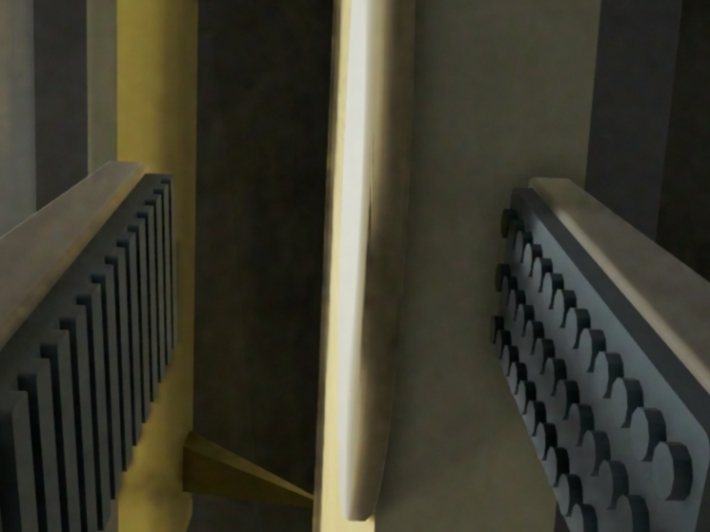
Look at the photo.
The distance from the camera to point (529,331) comes out to 83mm.
A straight line from point (529,331) to point (436,275) would be 34mm long.
From the lens, point (28,185) is about 752mm away.
The segment joining point (654,194) and point (292,256) has a length of 792mm.
In camera coordinates, point (319,218) has a depth of 979mm.
